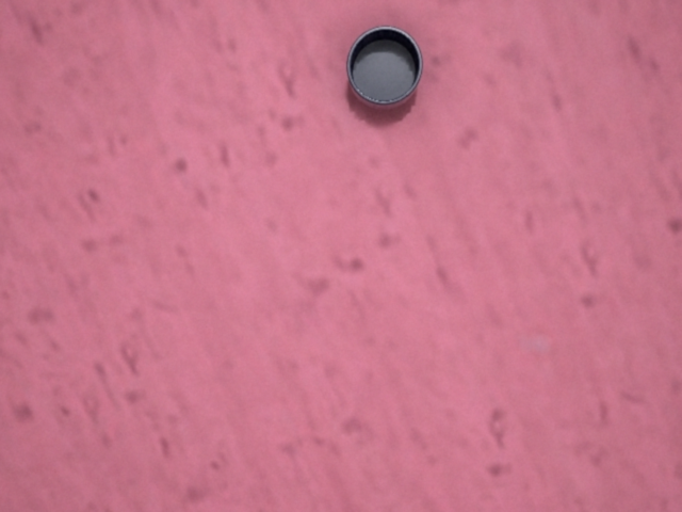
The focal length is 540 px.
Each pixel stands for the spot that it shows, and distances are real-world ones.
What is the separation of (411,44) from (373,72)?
0.012 meters

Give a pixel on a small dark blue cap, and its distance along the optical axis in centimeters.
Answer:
(388, 51), 13.5 centimeters

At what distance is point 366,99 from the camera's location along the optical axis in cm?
13.0

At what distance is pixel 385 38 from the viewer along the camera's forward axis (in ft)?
0.442

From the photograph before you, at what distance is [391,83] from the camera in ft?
0.446

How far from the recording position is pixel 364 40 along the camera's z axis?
0.427 feet

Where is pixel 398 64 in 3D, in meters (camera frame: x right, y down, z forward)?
(0.014, -0.048, 0.135)

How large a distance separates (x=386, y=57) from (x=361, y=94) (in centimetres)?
1.4

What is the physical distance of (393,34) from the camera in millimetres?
130

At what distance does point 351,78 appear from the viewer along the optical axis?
0.424 feet

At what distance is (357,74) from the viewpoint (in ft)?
0.447

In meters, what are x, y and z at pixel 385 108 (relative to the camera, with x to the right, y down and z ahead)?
(0.011, -0.037, 0.135)

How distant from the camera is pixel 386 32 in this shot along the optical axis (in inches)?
5.09
